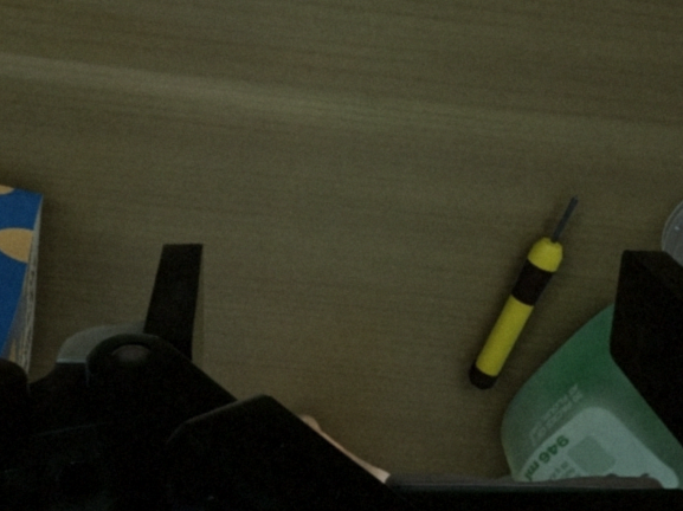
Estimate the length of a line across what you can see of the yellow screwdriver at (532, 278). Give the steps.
Real span ≈ 10.3 cm
Opposite edges: (477, 387), (576, 195)
Apparent span = √((576 − 477)² + (387 − 195)²) = 216 px
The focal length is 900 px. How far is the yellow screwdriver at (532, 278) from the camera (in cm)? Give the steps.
Depth = focal length × real span / apparent span = 900 × 10.3 / 216 = 42.9 cm
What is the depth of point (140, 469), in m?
0.115
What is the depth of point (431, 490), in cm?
9.5
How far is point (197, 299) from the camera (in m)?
0.137
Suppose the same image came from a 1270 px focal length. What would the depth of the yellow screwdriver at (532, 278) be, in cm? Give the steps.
Depth = focal length × real span / apparent span = 1270 × 10.3 / 216 = 60.6 cm
